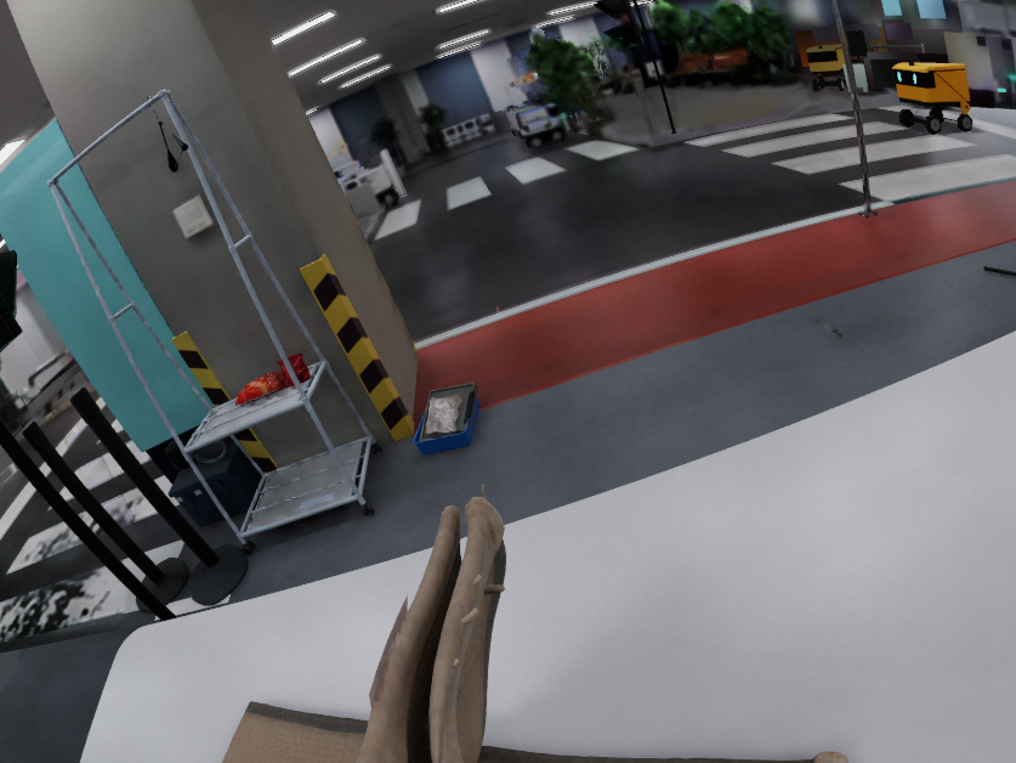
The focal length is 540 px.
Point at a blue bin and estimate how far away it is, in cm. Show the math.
Pixel: (447, 434)
Endpoints: (418, 424), (478, 413)
Span in the image = √((478 - 418)² + (424 - 413)²) = 61 px
True span ≈ 23.6 cm
Depth = focal length × true span / span in the image = 540 × 23.6 / 61 = 208.9 cm
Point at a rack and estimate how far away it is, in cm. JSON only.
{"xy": [306, 498], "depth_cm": 197.1}
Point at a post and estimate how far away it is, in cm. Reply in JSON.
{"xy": [100, 430], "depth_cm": 155.3}
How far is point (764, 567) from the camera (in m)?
0.315
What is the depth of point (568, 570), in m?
0.379
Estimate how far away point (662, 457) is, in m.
1.571
